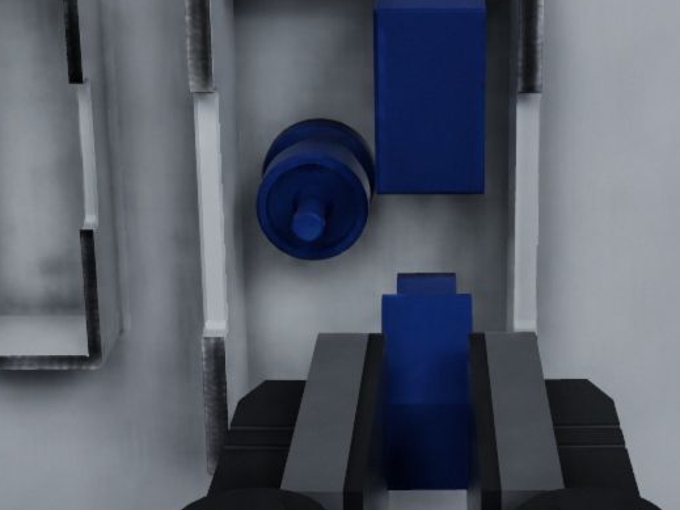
From where the picture was taken, the small blue component at (313, 218) is about 184 mm away.
The vector from the small blue component at (313, 218) to the spot at (353, 508) has a length of 60 mm.
From where the picture was taken, the spot at (353, 508) is about 129 mm away.
The distance from the camera to the spot at (461, 260) is 208 mm.
